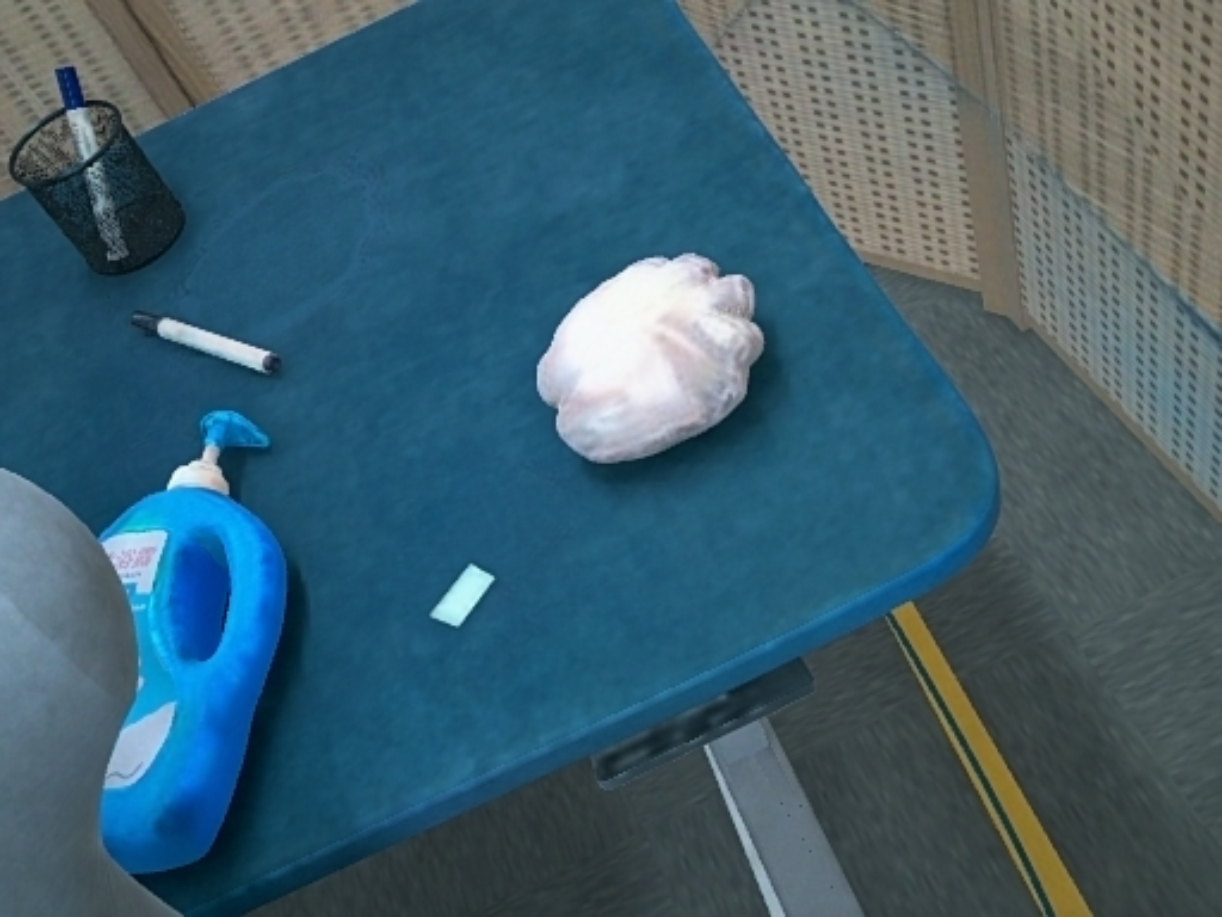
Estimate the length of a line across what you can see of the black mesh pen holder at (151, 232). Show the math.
Real size ~ 8.3 cm
Edges: (57, 225), (143, 151)
Size in pixels = sqrt((143 - 57)**2 + (225 - 151)**2) = 113 px
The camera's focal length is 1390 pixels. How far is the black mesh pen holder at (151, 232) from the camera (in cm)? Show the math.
Depth = focal length * real size / size in pixels = 1390 * 8.3 / 113 = 102.1 cm
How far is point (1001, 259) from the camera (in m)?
1.676
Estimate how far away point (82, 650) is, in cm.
35.2
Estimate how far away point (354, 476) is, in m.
0.859
